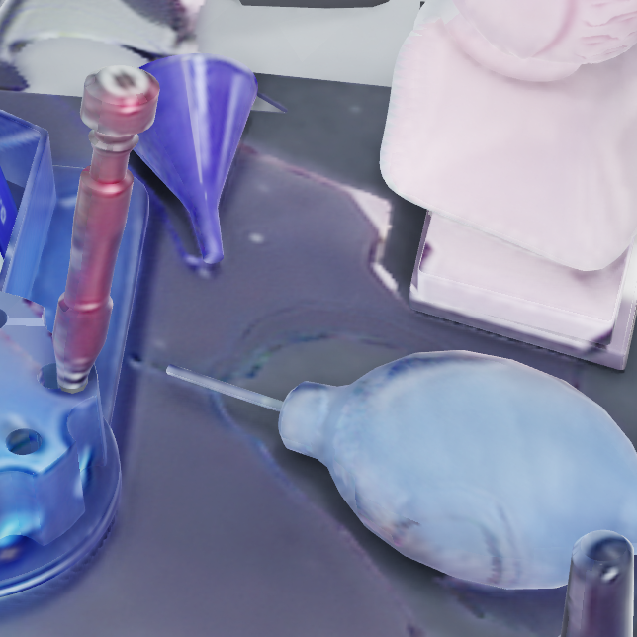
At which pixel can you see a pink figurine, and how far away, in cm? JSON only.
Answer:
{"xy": [513, 255], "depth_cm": 92.5}

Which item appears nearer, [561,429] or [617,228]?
[561,429]

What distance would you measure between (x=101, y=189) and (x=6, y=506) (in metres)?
0.085

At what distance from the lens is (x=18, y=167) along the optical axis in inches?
37.49

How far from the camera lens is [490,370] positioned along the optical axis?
85.0 cm

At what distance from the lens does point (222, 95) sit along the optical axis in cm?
94.9

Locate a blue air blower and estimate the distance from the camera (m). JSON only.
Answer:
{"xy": [551, 478], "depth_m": 0.829}

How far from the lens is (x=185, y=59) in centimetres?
94.8

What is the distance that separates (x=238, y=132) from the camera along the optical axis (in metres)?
0.955

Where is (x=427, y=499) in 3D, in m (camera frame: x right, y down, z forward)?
(0.025, 0.042, 0.838)

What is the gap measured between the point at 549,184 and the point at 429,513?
0.331ft

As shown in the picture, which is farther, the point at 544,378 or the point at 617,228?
the point at 617,228

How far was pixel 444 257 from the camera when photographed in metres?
0.924

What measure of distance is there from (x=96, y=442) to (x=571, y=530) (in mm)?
116

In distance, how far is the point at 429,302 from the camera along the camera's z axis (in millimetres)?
926

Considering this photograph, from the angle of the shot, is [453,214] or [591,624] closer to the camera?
[591,624]

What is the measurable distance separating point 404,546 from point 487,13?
0.129m

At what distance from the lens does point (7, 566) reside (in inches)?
33.27

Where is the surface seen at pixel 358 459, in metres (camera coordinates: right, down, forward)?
(0.009, 0.033, 0.851)

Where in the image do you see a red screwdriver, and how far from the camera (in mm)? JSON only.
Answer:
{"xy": [114, 114], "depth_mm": 782}
